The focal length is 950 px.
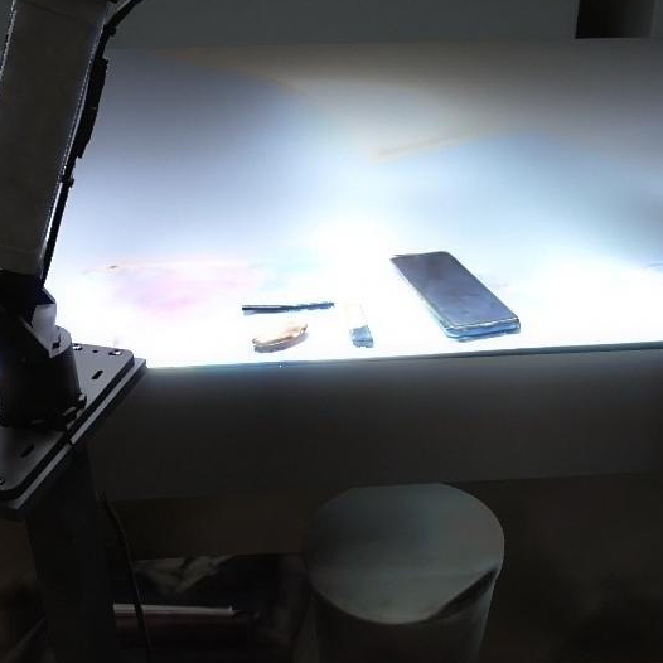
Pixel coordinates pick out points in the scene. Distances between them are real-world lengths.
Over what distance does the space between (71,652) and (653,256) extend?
72.3 centimetres

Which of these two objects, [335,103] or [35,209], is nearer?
[35,209]

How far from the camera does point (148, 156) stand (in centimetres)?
134.5

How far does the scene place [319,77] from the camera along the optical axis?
172.5 centimetres

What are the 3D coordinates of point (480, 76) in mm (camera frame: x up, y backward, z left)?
(462, -1730, -270)

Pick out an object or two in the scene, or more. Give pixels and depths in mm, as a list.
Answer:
- phone [473, 301]: 927 mm

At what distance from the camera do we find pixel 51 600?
824 millimetres

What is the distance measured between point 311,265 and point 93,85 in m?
0.43

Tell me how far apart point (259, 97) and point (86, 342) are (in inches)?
32.88

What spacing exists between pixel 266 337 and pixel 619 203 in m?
0.55

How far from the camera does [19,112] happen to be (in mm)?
614

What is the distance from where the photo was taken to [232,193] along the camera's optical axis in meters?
1.22

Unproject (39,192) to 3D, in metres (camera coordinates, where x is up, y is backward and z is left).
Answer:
(0.093, -0.642, 0.196)

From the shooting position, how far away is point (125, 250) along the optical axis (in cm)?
106.7

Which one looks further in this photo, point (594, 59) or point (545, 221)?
point (594, 59)

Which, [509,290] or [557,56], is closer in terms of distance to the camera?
[509,290]

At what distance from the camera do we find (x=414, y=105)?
156.8 centimetres

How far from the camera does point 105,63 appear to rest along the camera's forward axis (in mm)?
633
